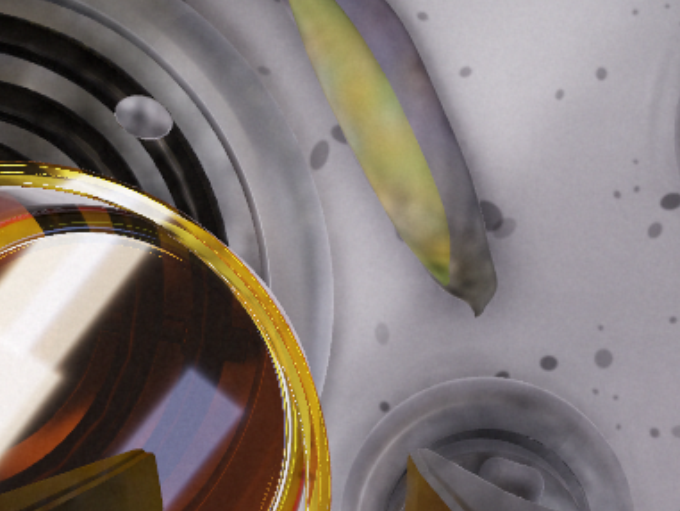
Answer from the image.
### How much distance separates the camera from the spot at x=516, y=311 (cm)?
18.8 centimetres

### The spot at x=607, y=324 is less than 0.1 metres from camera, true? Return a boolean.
false

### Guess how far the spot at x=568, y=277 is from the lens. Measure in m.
0.187 metres

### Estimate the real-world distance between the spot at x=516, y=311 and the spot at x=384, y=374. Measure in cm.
2.7 centimetres

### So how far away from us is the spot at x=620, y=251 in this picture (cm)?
18.7 centimetres

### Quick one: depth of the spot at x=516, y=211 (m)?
0.187 metres

